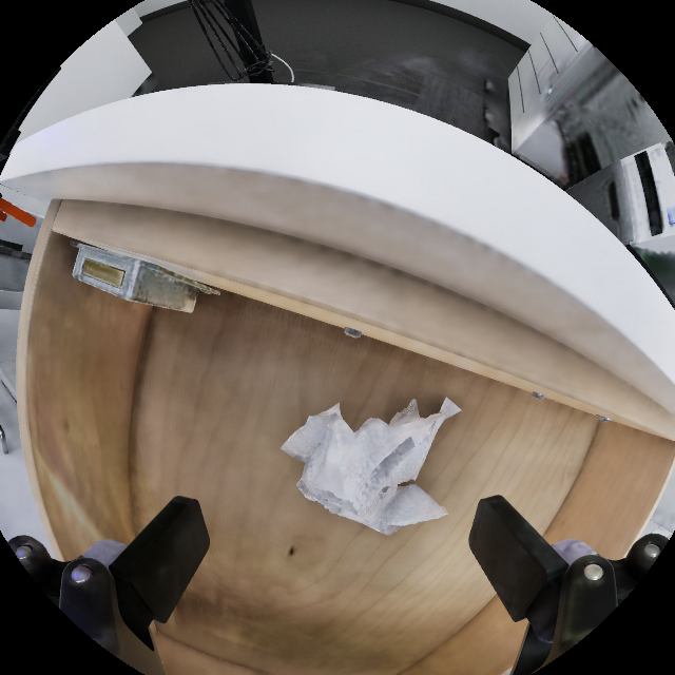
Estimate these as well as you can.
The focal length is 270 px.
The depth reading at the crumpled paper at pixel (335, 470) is 0.075 metres.
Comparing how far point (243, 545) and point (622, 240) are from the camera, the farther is point (622, 240).
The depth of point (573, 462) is 0.137 metres.
